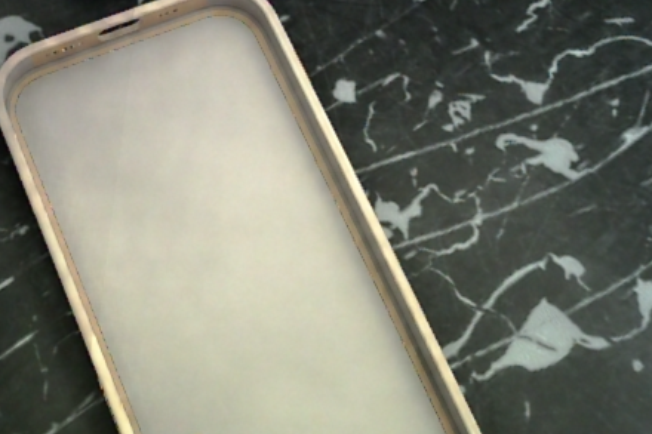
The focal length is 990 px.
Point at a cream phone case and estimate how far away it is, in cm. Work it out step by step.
Location: (280, 243)
Edge pixels: (93, 361), (385, 237)
Apparent span = √((385 - 93)² + (361 - 237)²) = 317 px
Physical span ≈ 7.6 cm
Distance = focal length × physical span / apparent span = 990 × 7.6 / 317 = 23.7 cm
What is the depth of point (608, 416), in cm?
23.6
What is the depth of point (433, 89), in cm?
25.8
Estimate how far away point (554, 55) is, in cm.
26.0
